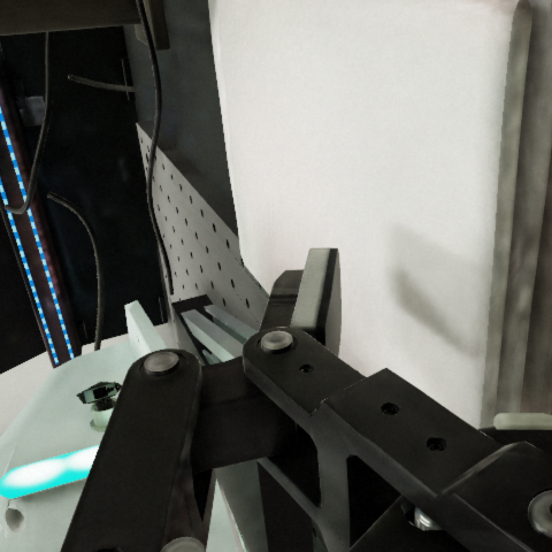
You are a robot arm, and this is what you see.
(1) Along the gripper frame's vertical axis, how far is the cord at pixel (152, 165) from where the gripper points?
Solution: down: 9.5 centimeters
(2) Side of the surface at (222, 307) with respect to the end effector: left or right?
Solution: left
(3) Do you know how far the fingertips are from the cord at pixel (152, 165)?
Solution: approximately 41.2 centimeters
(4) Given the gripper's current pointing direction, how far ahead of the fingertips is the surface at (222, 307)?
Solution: approximately 21.0 centimeters
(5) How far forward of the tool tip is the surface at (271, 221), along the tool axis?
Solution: approximately 6.4 centimeters
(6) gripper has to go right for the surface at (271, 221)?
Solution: no
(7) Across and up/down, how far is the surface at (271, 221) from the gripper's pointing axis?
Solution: left: 7.2 centimeters, then down: 2.0 centimeters
